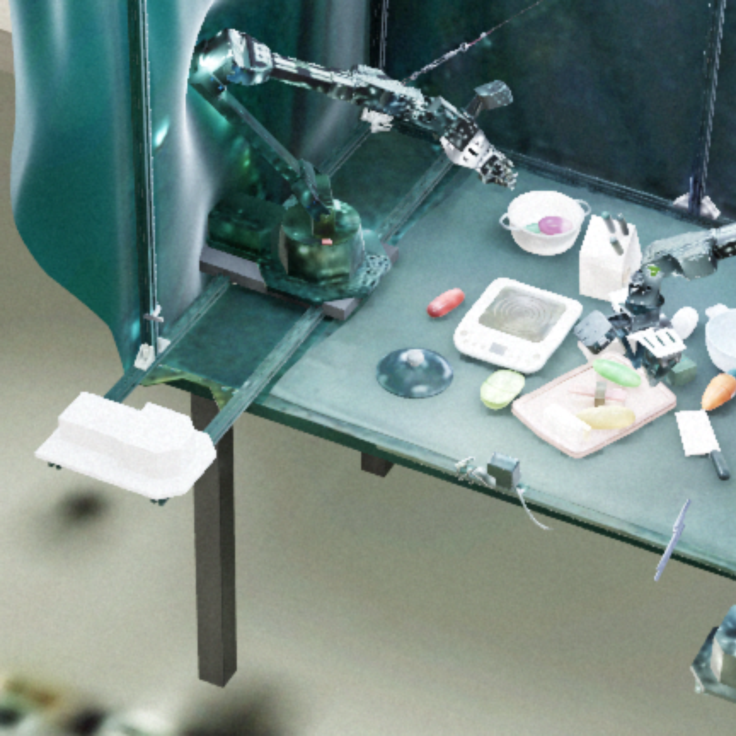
would the white kitchen appliance be more than 0.07 m across
A: No
B: Yes
Answer: B
Roughly how long would you say the dark dome is?
A: 0.12 m
B: 0.19 m
C: 0.07 m
Answer: A
